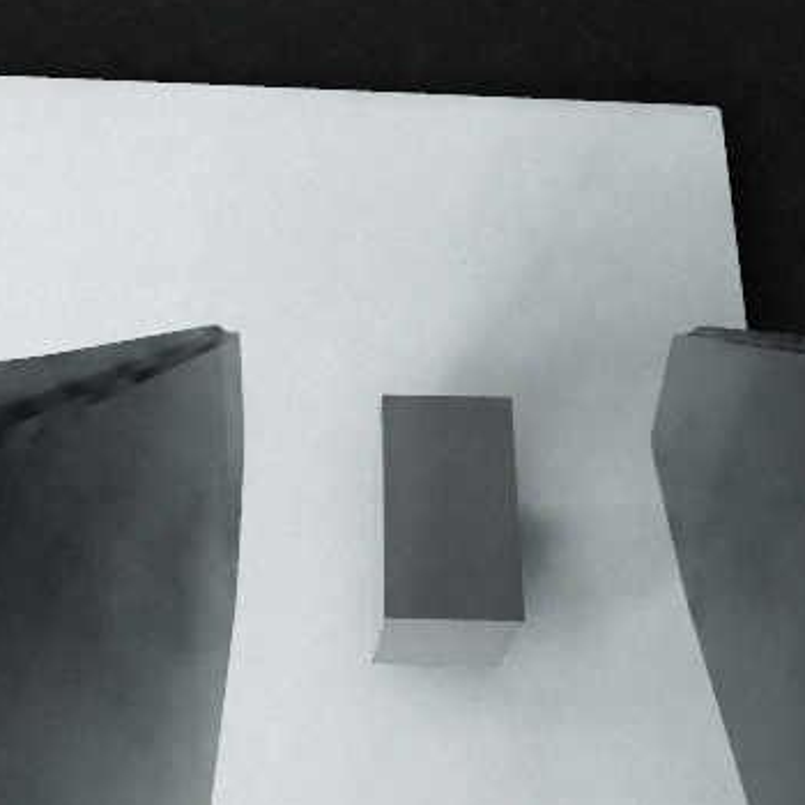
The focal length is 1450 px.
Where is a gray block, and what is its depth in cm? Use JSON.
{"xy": [442, 601], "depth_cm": 12.6}
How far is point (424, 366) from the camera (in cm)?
16.6
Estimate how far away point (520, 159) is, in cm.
18.1
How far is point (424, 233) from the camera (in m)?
0.175
